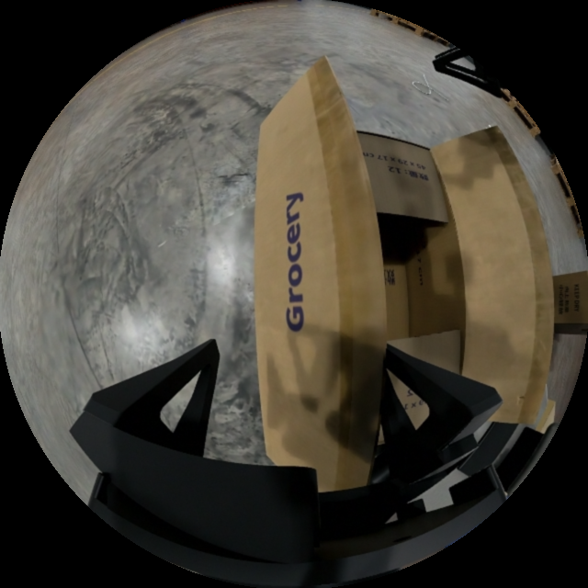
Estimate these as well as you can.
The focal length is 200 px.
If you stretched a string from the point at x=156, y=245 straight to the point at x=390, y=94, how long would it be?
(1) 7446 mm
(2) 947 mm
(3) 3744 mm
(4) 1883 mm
(2) 947 mm

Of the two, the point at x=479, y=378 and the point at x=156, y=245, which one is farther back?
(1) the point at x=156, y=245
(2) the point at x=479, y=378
(1) the point at x=156, y=245

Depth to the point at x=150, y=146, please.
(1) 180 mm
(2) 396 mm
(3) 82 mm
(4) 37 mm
(2) 396 mm

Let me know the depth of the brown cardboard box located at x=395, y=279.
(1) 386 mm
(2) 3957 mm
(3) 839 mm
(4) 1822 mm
(1) 386 mm

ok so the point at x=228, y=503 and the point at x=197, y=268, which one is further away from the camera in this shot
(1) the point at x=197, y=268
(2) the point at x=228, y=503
(1) the point at x=197, y=268

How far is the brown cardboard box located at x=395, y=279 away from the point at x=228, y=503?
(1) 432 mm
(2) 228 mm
(1) 432 mm

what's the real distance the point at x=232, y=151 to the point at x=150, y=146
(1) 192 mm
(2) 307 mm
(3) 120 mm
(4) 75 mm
(2) 307 mm

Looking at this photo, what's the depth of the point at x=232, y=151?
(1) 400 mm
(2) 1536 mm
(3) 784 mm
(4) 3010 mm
(1) 400 mm

